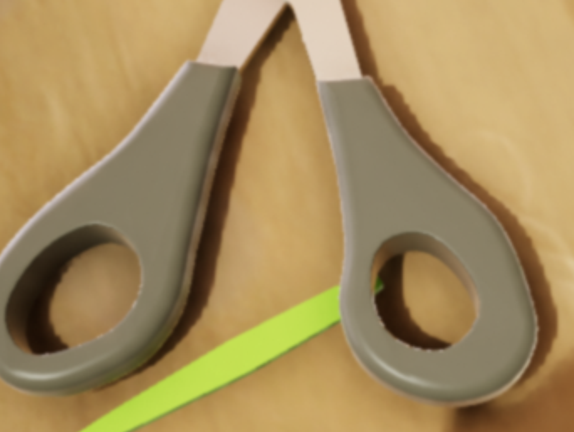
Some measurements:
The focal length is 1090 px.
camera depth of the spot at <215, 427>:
17.0 cm.
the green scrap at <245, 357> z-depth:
17.0 cm.
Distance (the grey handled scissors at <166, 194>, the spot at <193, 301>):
1.8 cm.
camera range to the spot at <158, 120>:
17.8 cm.
